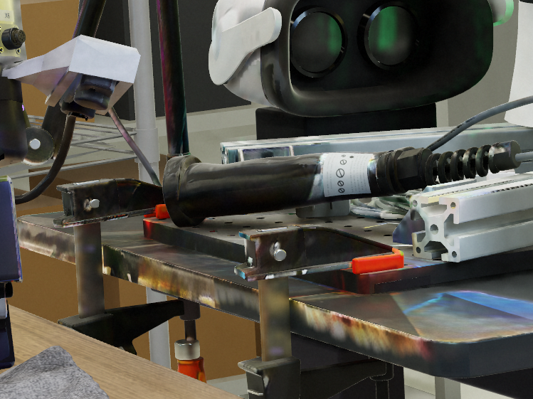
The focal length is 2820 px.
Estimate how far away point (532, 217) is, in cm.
180.1
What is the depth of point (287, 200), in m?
1.872
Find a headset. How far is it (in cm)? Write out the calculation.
Position in the image: (322, 48)
Edge pixels: (209, 46), (493, 31)
Size in pixels = sqrt((493 - 209)^2 + (46 - 31)^2) = 284 px
True size: about 21.0 cm
Distance = focal length * true size / size in pixels = 2820 * 21.0 / 284 = 208.5 cm
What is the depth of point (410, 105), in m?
2.100
